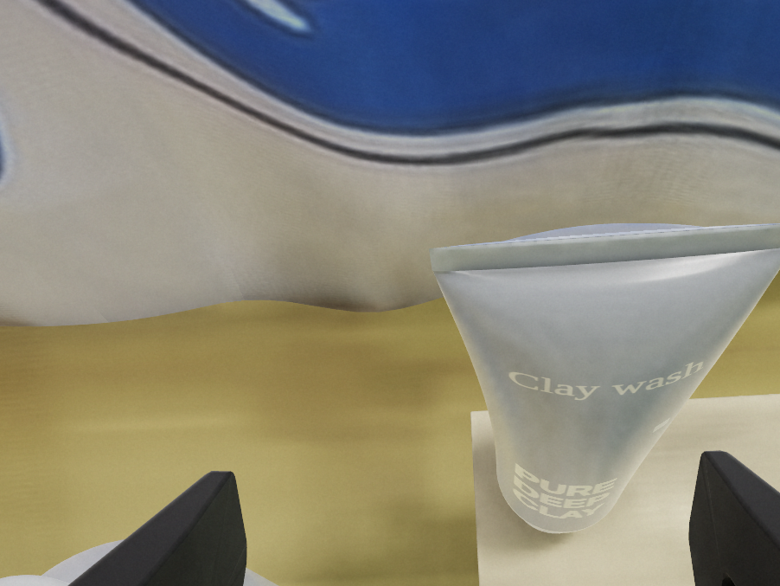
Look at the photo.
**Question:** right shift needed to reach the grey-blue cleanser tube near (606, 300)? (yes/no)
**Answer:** Yes.

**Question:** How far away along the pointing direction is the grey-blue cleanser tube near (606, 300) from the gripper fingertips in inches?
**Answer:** 0.5 in.

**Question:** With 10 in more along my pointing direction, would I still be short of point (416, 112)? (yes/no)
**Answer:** No.

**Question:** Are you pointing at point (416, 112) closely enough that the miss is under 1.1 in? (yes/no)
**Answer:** Yes.

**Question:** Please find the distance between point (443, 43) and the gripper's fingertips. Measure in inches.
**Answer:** 5.3 in.

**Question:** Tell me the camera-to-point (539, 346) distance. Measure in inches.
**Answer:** 4.7 in.

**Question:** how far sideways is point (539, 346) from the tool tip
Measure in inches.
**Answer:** Right 0.4 in.

